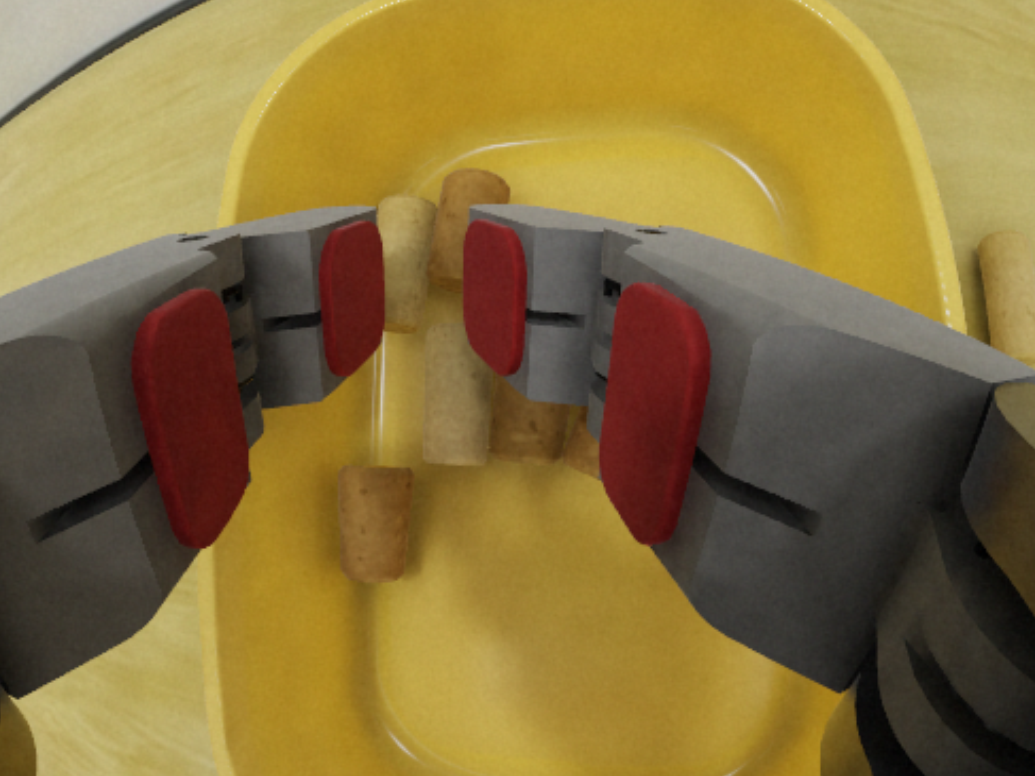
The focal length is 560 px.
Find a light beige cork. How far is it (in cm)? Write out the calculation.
Location: (457, 411)
Endpoints: (425, 393), (490, 395)
Apparent span = sqrt((490 - 425)**2 + (395 - 393)**2) = 65 px
Physical span ~ 1.8 cm
Depth = focal length * physical span / apparent span = 560 * 1.8 / 65 = 15.5 cm
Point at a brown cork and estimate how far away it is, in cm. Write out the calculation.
Location: (383, 504)
Endpoints: (376, 465), (376, 582)
Apparent span = 582 - 465 = 117 px
Physical span ~ 3.4 cm
Depth = focal length * physical span / apparent span = 560 * 3.4 / 117 = 16.3 cm
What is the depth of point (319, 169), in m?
0.16
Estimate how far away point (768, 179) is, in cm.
14.5
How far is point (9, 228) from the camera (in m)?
0.28
